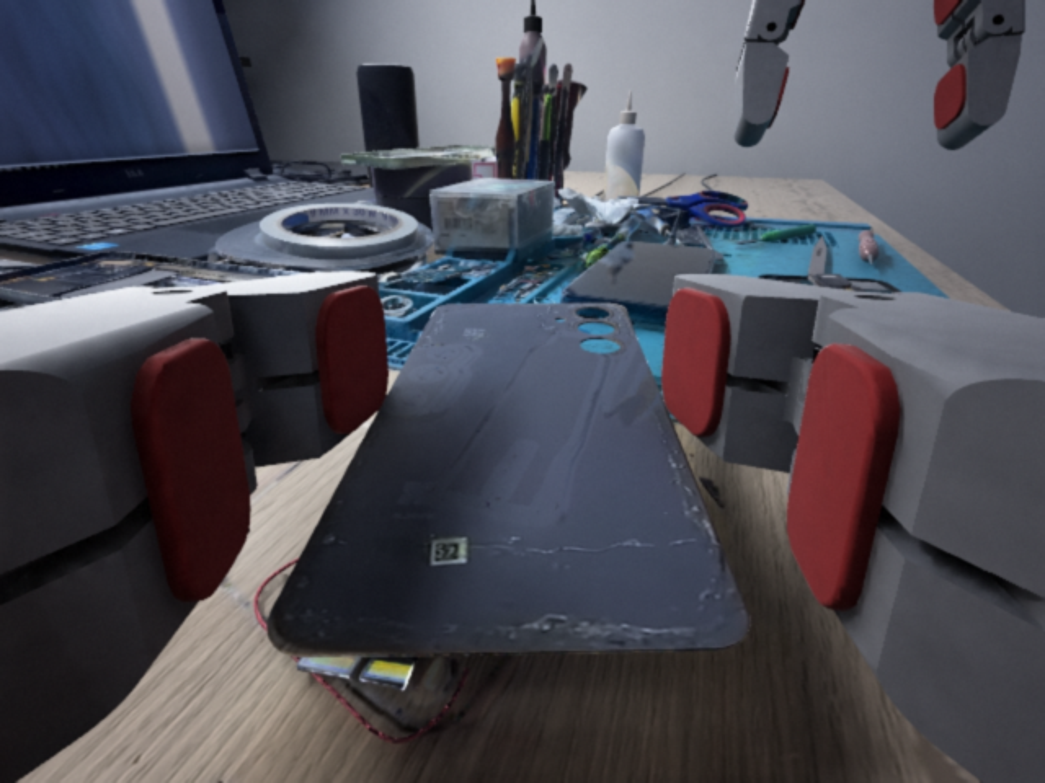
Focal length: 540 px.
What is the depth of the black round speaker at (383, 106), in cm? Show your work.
True size ≈ 7.5 cm
Edges: (361, 108), (416, 104)
Size in pixels = √((416 − 361)² + (108 − 104)²) = 55 px
Distance = focal length × true size ÷ size in pixels = 540 × 7.5 ÷ 55 = 73.6 cm
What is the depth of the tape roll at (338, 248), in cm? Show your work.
True size ≈ 9.9 cm
Edges: (261, 231), (417, 231)
Size in pixels = 417 − 261 = 156 px
Distance = focal length × true size ÷ size in pixels = 540 × 9.9 ÷ 156 = 34.3 cm
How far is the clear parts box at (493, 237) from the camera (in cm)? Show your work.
True size ≈ 4.0 cm
Edges: (491, 199), (495, 260)
Size in pixels = √((495 − 491)² + (260 − 199)²) = 61 px
Distance = focal length × true size ÷ size in pixels = 540 × 4.0 ÷ 61 = 35.4 cm
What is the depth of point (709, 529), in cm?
10.0
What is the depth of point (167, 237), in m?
0.396
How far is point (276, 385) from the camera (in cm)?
10.7
